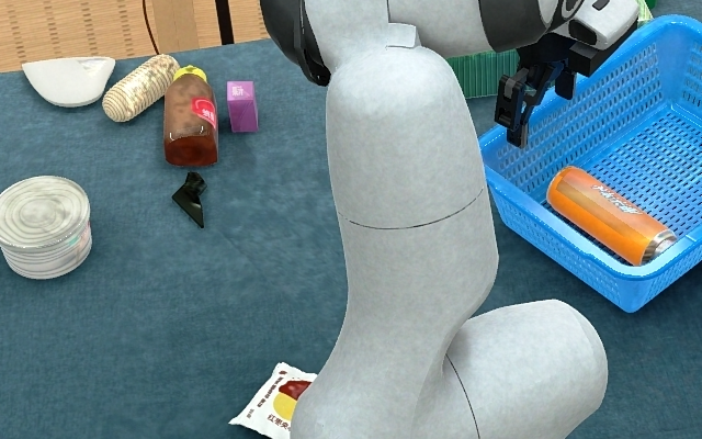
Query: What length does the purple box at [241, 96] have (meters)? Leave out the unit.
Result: 0.06
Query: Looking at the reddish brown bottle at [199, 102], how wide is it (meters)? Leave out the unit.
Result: 0.06
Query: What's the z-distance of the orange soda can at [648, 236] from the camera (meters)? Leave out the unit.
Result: 1.87
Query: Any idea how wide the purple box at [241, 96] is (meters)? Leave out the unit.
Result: 0.03
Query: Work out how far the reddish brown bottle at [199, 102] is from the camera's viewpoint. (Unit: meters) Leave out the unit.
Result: 2.08
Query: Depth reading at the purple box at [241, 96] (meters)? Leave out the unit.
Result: 2.07
